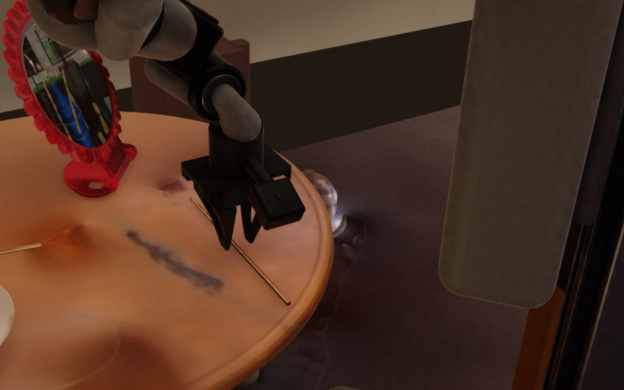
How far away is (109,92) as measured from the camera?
3.466 ft

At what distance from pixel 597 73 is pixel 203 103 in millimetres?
367

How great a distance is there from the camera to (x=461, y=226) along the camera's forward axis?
1.992ft

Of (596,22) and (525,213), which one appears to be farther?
(525,213)

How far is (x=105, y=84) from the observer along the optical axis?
105.6cm

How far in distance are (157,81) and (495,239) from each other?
34.1 cm

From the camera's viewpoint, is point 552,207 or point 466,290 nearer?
point 552,207

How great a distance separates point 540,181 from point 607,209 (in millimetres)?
80

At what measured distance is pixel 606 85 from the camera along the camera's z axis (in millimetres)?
547

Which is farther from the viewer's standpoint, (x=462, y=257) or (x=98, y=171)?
(x=98, y=171)

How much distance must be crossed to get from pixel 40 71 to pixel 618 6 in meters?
0.660

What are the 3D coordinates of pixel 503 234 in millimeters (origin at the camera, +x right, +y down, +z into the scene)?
(145, 30, 599)

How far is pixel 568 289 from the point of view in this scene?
737mm

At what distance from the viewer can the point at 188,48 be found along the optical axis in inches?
26.99

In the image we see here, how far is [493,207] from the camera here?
1.935ft

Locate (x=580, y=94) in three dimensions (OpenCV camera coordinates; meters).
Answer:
(0.180, -0.067, 0.531)

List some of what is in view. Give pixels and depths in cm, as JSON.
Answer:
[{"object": "wooden chopstick", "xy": [278, 290], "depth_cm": 82.7}, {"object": "red framed mirror", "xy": [113, 160], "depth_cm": 101.9}]

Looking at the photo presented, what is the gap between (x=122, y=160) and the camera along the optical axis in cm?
104.0
